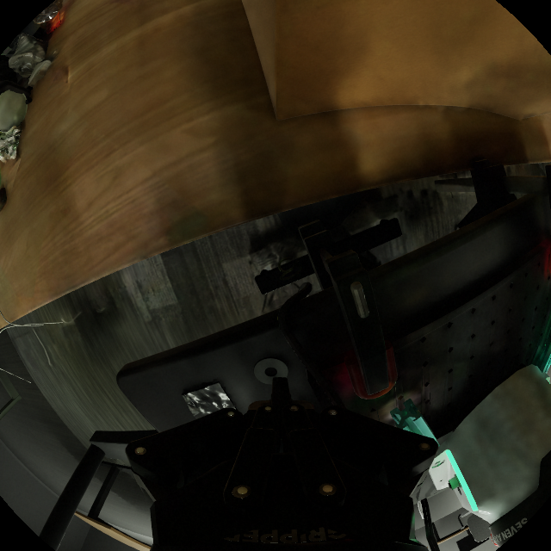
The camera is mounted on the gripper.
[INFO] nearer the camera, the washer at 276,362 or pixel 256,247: the washer at 276,362
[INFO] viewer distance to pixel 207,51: 165 millimetres
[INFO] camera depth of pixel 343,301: 111 millimetres
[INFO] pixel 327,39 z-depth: 75 millimetres
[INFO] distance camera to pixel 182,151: 198 millimetres
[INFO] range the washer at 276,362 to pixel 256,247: 791 millimetres
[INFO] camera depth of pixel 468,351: 153 millimetres
